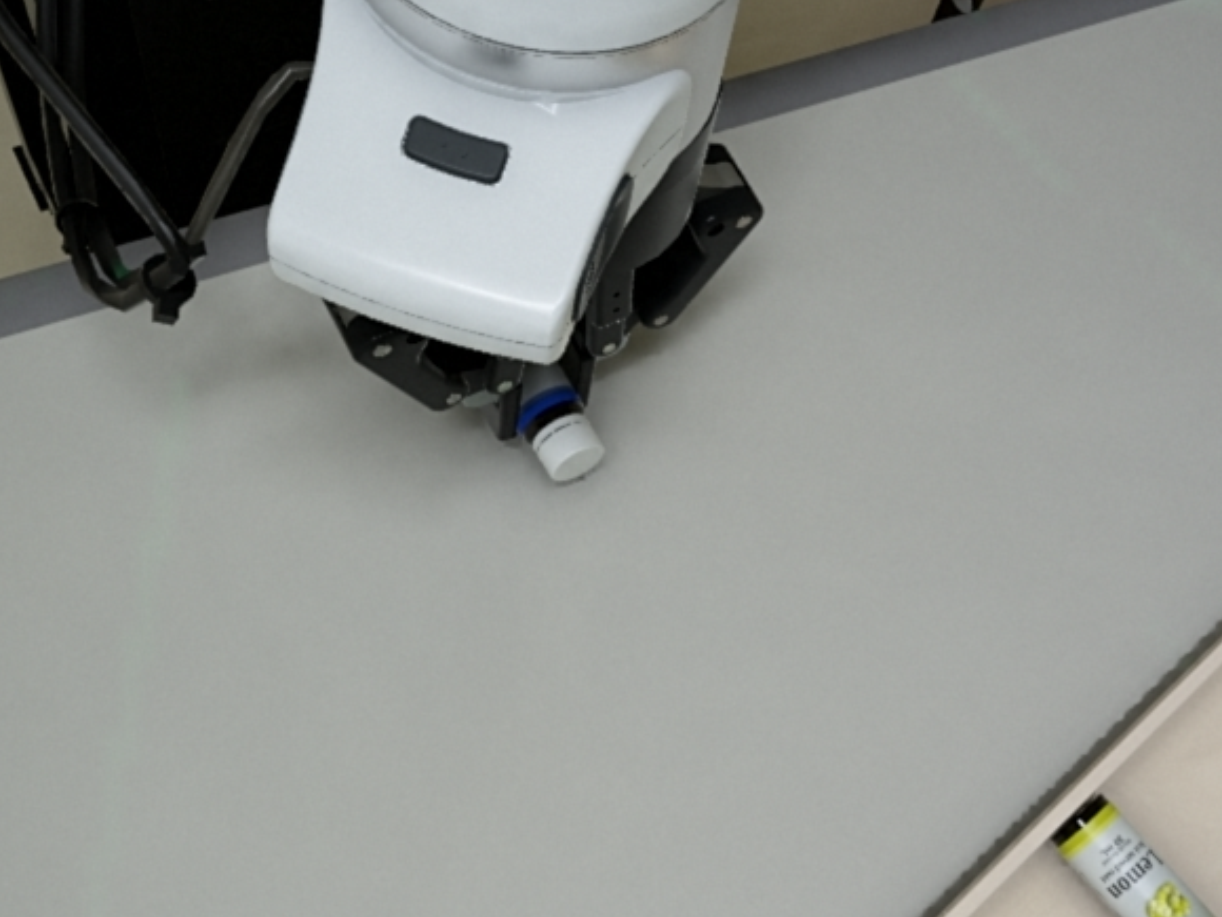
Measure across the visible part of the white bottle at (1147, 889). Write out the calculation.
Actual span ≈ 2.3 cm
Edge pixels: (1118, 916), (1171, 868)
Apparent span = √((1171 - 1118)² + (916 - 868)²) = 72 px
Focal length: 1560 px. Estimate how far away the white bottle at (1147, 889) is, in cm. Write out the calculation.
Depth = focal length · actual span / apparent span = 1560 · 2.3 / 72 = 49.8 cm
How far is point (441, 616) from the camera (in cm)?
51.6
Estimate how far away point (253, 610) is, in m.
0.504
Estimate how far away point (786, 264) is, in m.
0.602
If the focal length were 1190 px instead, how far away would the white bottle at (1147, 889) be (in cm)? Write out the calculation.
Depth = focal length · actual span / apparent span = 1190 · 2.3 / 72 = 38.0 cm
